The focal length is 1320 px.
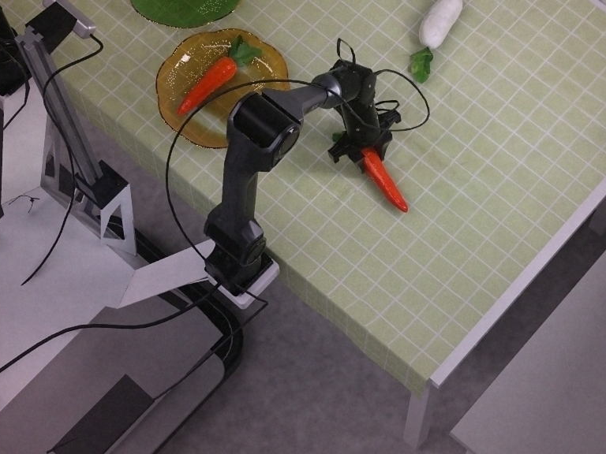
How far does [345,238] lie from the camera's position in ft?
7.743

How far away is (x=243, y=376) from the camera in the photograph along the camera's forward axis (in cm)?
304.6

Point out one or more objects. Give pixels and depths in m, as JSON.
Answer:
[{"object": "orange carrot", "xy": [385, 182], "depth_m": 2.362}, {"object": "white radish", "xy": [429, 27], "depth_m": 2.451}]

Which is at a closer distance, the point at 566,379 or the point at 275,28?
the point at 566,379

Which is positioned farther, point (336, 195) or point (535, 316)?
point (535, 316)

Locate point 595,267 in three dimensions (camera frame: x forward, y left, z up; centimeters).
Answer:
(232.9, -51.8, -7.2)

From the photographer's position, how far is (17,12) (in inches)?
100.38

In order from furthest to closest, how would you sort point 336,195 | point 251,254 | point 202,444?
point 202,444 → point 336,195 → point 251,254

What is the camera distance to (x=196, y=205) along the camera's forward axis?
8.152 feet

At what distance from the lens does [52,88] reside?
201.4 centimetres

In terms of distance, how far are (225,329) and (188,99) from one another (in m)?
0.706

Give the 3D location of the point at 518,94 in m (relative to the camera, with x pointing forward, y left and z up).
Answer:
(2.452, -0.400, 0.246)

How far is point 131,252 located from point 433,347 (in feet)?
2.093

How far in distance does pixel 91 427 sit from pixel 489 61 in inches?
38.92

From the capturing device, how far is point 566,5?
2518 millimetres

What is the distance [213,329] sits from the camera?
2.868 meters

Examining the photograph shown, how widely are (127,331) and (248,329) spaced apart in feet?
1.799

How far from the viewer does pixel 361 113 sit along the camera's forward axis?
87.85 inches
